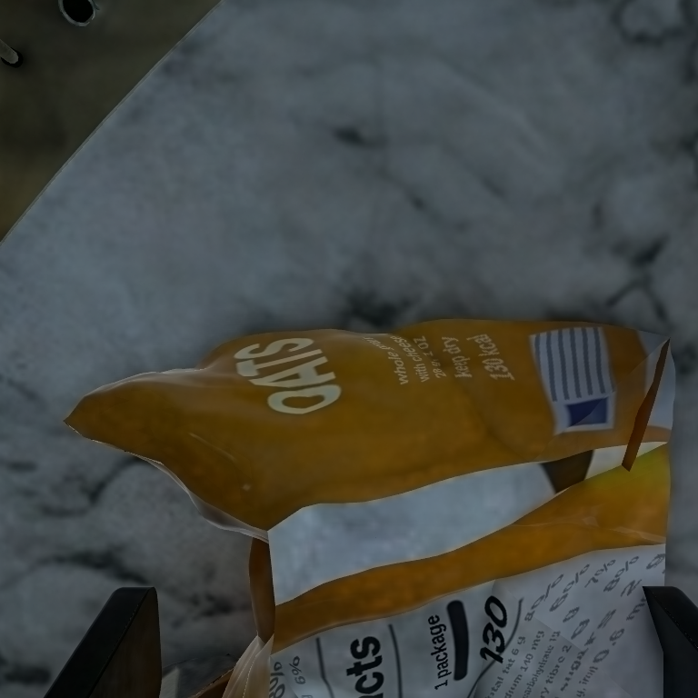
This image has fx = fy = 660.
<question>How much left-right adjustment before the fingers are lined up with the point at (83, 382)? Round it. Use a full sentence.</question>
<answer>The TCP must translate sideways to align with the point at (83, 382), by 7 cm left.</answer>
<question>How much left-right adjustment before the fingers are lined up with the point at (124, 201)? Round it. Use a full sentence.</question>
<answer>The TCP must translate sideways to align with the point at (124, 201), by 6 cm left.</answer>
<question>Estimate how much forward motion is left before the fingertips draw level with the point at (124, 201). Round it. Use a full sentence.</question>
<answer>In the pointing direction, the distance still to close between the jaws and the point at (124, 201) is 4 cm.</answer>
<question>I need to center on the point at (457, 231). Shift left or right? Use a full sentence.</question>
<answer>Horizontally, the point at (457, 231) is offset from the gripper to the right.</answer>
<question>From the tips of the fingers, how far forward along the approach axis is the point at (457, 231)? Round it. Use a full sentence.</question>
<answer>The gripper's remaining advance to be level with the point at (457, 231) is 4 cm.</answer>
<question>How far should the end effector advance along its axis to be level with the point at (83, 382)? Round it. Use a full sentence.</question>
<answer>Along where the gripper points, the separation between its tips and the point at (83, 382) is 4 cm.</answer>
